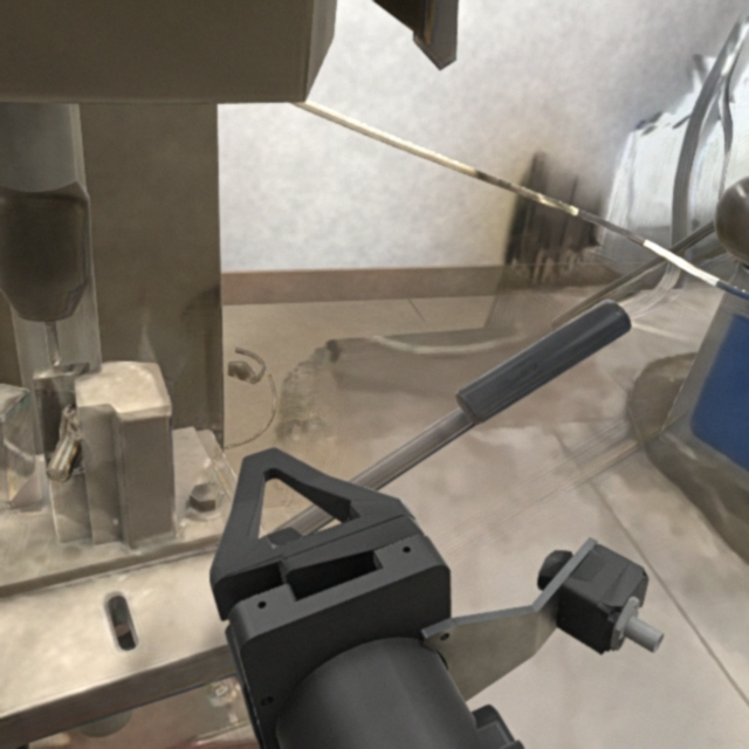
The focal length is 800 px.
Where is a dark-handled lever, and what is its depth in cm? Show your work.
Location: (603, 327)
Endpoints: (475, 379), (498, 414)
Apparent span = √((498 - 475)² + (414 - 379)²) = 42 px
Actual span ≈ 2.2 cm
Depth = focal length × actual span / apparent span = 800 × 2.2 / 42 = 41.9 cm
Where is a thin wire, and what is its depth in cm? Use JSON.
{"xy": [595, 219], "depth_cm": 82.2}
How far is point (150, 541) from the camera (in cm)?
38.7
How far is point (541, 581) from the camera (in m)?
0.286
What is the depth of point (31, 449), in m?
0.366
